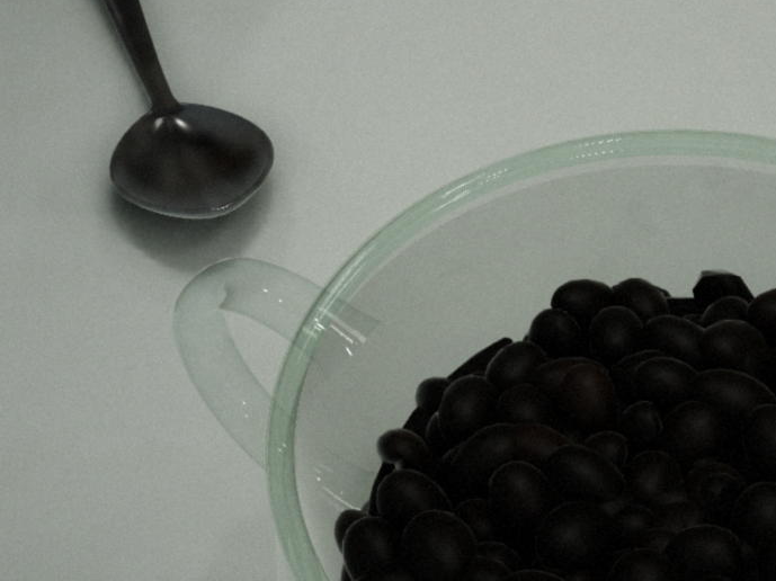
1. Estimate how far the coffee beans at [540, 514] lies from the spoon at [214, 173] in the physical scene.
0.141 meters
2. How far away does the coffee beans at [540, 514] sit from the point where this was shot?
0.214 meters
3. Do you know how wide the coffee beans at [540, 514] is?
0.014 meters
